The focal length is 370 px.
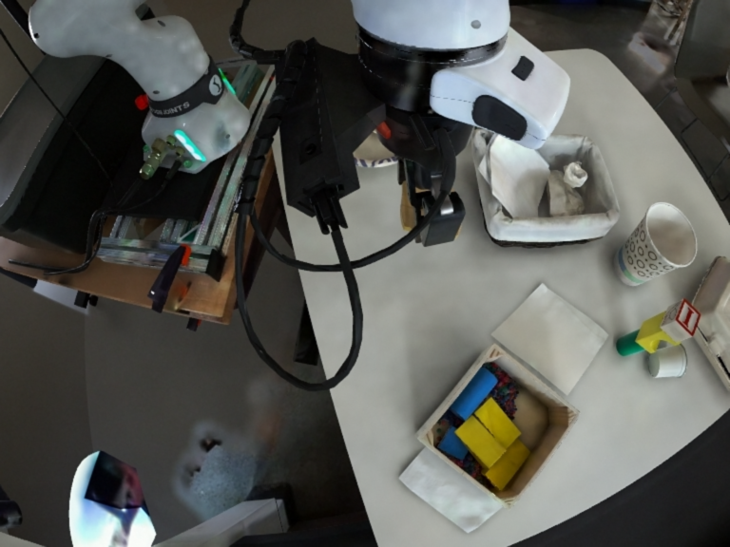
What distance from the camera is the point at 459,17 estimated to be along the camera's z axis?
5.34 inches

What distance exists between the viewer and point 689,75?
905 mm

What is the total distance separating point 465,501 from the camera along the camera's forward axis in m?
0.368

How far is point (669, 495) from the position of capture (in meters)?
0.504

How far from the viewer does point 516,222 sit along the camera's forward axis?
39.2cm

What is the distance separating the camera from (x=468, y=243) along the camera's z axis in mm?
486

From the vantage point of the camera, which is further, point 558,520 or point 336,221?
point 558,520

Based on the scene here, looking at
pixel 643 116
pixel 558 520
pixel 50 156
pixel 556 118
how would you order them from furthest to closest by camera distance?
pixel 643 116
pixel 50 156
pixel 558 520
pixel 556 118

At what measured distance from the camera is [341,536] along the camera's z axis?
59.3 cm

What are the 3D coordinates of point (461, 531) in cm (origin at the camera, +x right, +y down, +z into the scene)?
(11.7, 31.2, 35.6)

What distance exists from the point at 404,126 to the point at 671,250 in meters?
0.429

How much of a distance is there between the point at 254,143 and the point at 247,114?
457mm

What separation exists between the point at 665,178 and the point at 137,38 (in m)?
0.841

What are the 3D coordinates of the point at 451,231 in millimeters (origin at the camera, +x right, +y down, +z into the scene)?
(67, -33, 281)

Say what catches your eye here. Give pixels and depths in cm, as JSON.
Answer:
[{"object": "napkin", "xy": [546, 332], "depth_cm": 42.8}, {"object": "yellow block", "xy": [488, 451], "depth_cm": 36.1}, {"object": "patterned paper cup", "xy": [648, 246], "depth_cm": 34.7}, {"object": "crumpled paper", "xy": [566, 196], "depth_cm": 44.9}, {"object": "wooden box", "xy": [534, 404], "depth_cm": 39.7}]

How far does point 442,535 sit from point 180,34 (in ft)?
2.348

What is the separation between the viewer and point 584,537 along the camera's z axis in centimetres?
51.6

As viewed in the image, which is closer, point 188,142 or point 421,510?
point 421,510
